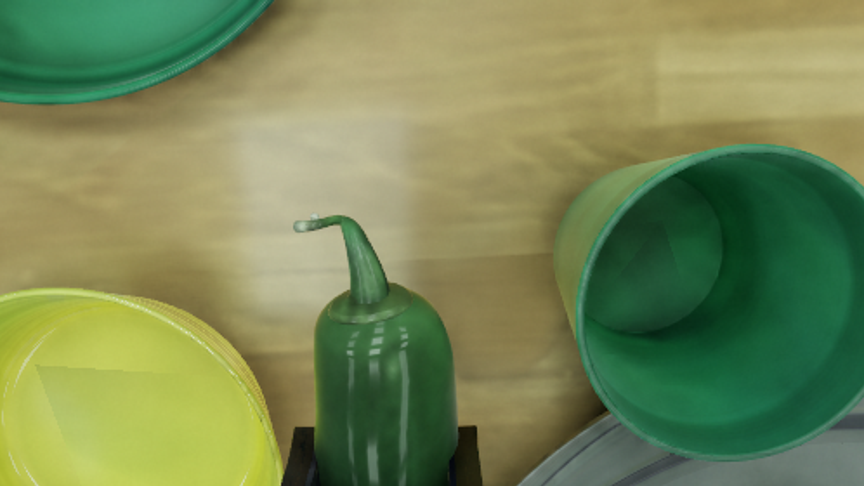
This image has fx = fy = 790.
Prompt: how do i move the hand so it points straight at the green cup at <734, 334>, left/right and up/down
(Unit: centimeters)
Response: Right 10.4 centimeters; up 1.1 centimeters.

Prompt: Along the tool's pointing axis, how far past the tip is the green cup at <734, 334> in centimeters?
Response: 5.1 centimeters.

